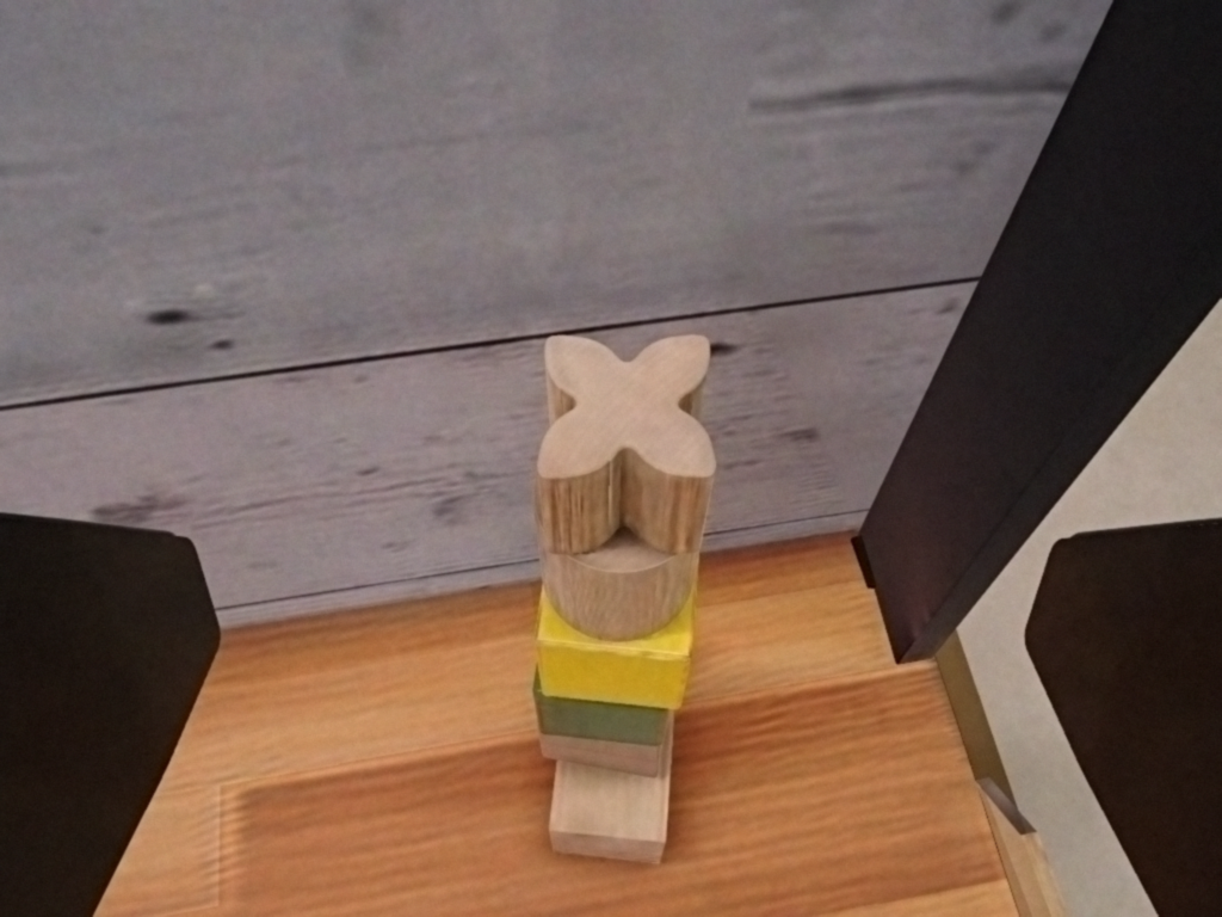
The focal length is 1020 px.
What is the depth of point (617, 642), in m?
0.183
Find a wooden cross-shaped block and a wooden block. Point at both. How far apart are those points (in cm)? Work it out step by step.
Wooden cross-shaped block: pixel (604, 402), depth ~ 14.3 cm
Wooden block: pixel (621, 818), depth ~ 25.3 cm
Offset in the image plane ~ 9.6 cm
Depth offset = 25.3 - 14.3 = 11.0 cm
Distance = sqrt(offset in the image plane**2 + depth offset**2) = sqrt(9.6**2 + 11.0**2) = 14.6 cm
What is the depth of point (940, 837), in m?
0.279
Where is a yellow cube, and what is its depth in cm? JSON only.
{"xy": [575, 659], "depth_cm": 18.7}
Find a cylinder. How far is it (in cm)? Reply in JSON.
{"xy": [616, 599], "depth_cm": 16.6}
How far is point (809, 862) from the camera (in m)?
0.276
